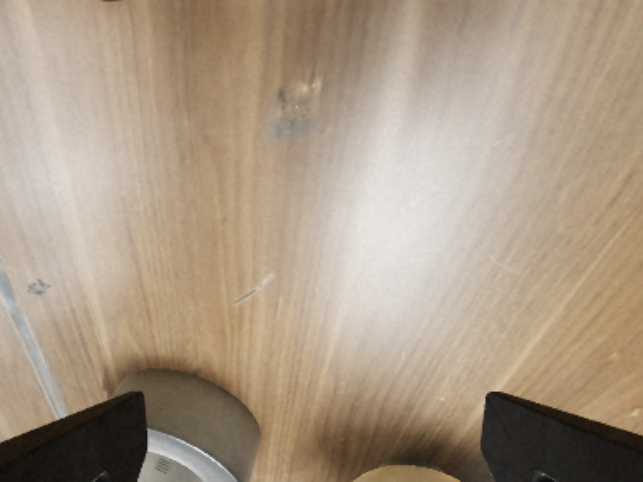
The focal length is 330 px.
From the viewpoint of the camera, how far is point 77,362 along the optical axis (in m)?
0.27

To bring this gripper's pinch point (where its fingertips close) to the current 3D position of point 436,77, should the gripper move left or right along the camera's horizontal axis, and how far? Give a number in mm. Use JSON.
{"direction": "right", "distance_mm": 47}

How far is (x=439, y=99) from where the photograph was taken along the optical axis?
0.14m

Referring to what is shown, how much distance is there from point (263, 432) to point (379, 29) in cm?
30.3

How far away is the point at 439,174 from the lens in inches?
6.25

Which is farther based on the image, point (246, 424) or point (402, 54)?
point (246, 424)

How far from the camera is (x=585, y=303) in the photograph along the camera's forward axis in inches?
7.30

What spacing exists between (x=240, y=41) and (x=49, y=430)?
147 millimetres

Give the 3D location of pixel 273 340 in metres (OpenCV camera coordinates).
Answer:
(-0.034, 0.069, 0.227)

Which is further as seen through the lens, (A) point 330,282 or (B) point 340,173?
(A) point 330,282

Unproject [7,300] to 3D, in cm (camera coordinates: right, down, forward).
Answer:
(-25.4, 4.8, 24.2)

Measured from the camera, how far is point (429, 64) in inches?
5.40

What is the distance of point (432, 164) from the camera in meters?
0.16

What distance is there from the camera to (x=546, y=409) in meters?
0.06

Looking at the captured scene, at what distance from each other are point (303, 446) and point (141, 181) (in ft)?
0.83

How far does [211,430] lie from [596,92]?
28.3 centimetres

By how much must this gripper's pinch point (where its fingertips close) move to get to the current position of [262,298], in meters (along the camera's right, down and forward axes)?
(-0.037, -0.001, 0.138)

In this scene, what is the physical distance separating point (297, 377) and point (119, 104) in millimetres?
207

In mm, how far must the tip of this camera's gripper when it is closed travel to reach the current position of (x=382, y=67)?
130

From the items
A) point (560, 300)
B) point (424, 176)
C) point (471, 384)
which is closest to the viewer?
point (424, 176)

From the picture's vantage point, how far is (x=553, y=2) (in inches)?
4.92

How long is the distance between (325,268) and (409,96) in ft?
0.32

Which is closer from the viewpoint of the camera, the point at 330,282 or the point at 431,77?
the point at 431,77

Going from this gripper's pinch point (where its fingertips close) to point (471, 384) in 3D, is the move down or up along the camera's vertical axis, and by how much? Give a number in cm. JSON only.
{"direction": "down", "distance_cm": 5.4}

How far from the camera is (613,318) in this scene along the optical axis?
188mm

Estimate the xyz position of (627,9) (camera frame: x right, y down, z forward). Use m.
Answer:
(0.102, -0.079, 0.125)

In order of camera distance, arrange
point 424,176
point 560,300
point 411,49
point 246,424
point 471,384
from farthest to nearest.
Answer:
point 246,424, point 471,384, point 560,300, point 424,176, point 411,49
